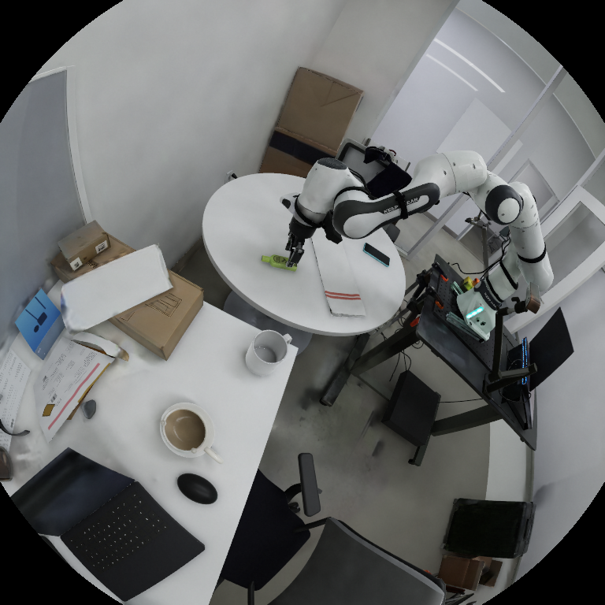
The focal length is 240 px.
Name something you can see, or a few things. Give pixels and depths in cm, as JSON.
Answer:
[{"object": "white envelope", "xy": [124, 276], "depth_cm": 45.9}, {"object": "laptop", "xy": [165, 538], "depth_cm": 26.8}, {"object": "long brown cardboard box", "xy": [173, 313], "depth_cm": 48.9}, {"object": "computer mouse", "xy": [207, 492], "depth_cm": 35.7}]

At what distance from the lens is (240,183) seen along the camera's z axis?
0.974m

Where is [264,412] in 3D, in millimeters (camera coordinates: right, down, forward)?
(-90, 259, 527)

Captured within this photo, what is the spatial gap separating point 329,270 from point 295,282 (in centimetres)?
15.2

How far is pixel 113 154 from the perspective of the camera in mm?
480

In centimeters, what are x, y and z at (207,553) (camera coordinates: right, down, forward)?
(-20.3, 53.6, 28.7)

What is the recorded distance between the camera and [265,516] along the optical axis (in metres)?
0.566

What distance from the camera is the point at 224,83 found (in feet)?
2.386

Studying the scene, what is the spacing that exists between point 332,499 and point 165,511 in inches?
42.71

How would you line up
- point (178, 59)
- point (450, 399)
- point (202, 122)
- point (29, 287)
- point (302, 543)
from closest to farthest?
point (29, 287) < point (178, 59) < point (302, 543) < point (202, 122) < point (450, 399)

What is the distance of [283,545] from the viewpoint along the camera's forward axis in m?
0.516

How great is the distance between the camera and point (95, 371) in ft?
1.267

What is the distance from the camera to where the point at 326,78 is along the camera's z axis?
1230 millimetres

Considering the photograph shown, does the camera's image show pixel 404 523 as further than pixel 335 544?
Yes

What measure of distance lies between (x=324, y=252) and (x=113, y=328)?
0.751 meters

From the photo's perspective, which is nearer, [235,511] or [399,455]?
[235,511]

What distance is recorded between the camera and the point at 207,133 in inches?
35.51

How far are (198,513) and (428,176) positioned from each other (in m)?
0.881
